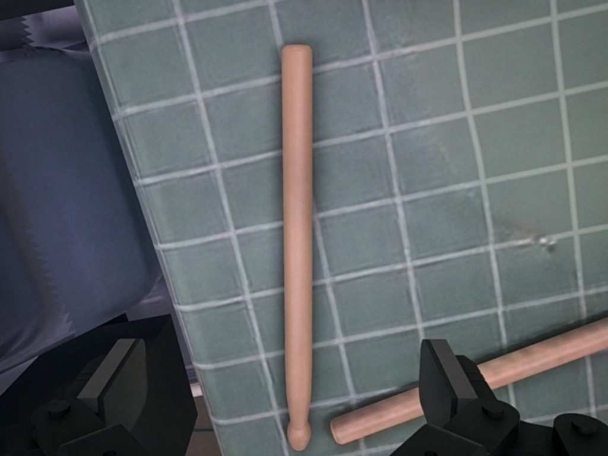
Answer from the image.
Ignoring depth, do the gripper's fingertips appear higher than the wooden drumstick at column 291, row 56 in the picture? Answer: no
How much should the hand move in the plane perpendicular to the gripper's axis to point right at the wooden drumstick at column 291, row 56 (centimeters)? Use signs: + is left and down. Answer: [0.0, -9.8]
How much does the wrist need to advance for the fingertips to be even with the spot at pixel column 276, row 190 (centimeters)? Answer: 14.9
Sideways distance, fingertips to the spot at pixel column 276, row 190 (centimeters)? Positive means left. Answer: 0.9
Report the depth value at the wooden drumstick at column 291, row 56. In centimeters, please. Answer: 29.1
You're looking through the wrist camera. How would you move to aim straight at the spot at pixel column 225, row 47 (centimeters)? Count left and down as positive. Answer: [3.5, -10.3]
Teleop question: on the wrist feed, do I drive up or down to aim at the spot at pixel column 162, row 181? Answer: up
